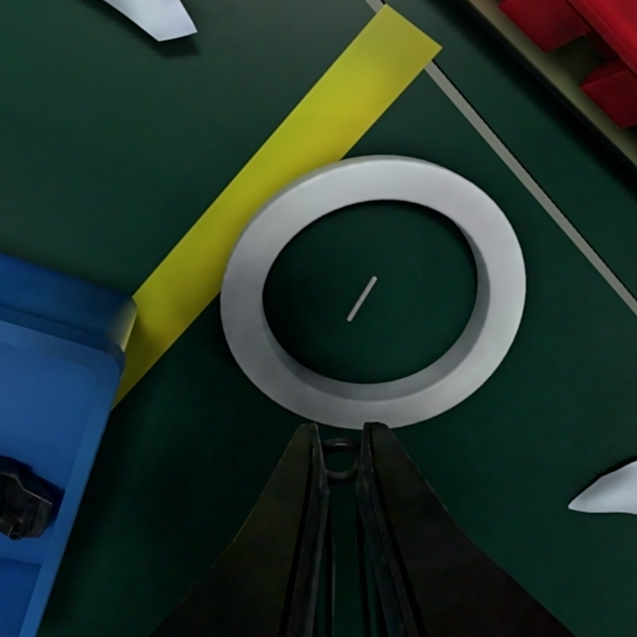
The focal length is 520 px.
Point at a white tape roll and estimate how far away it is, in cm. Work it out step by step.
Pixel: (321, 395)
Opposite edges: (221, 292), (525, 292)
Size in the image = 525 - 221 = 304 px
Real size ≈ 10.4 cm
Distance = focal length * real size / size in the image = 520 * 10.4 / 304 = 17.8 cm
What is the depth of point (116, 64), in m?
0.154
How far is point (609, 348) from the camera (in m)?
0.209
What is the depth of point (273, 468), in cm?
20.9
